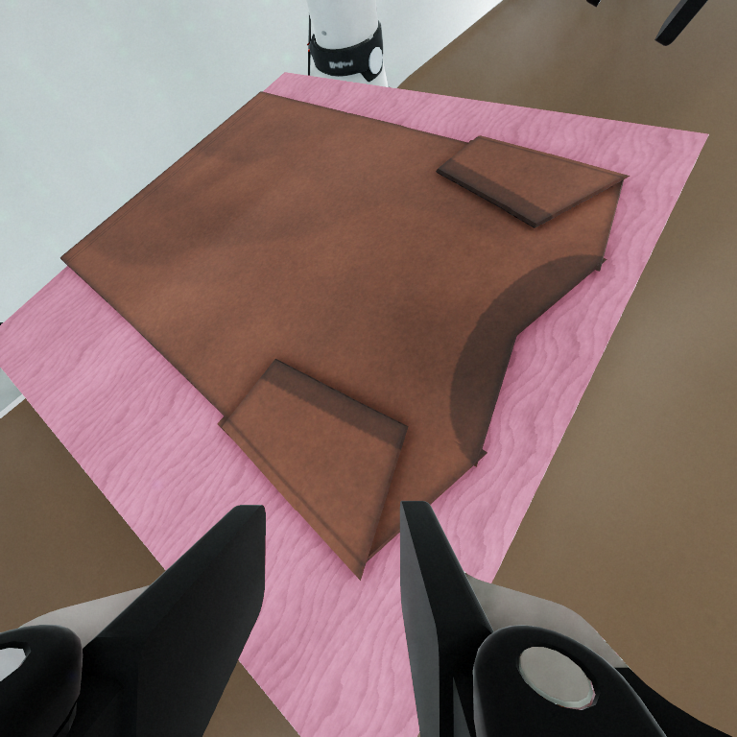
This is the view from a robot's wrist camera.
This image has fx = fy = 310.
Of the two, the spot at pixel (146, 311) and the spot at pixel (218, 585), which one is farther back?
Options: the spot at pixel (218, 585) | the spot at pixel (146, 311)
Answer: the spot at pixel (146, 311)
How far is the spot at pixel (624, 62) from me, looking through this camera?
Options: 10.4 inches | 17.5 inches
Answer: 17.5 inches
distance from camera to the spot at pixel (602, 565)?
Options: 17.1 inches | 8.8 inches
Answer: 8.8 inches
Is the spot at pixel (324, 639) more in the foreground than the spot at pixel (272, 269)?
Options: No | Yes
Answer: Yes
What's the depth of the spot at pixel (479, 93) in this frame?
Options: 8.2 inches | 12.4 inches | 28.5 inches | 18.8 inches
Answer: 18.8 inches
Report the point-to-point distance between the spot at pixel (479, 93) and the spot at pixel (602, 565).
Options: 24.1 inches | 15.1 inches
Answer: 24.1 inches
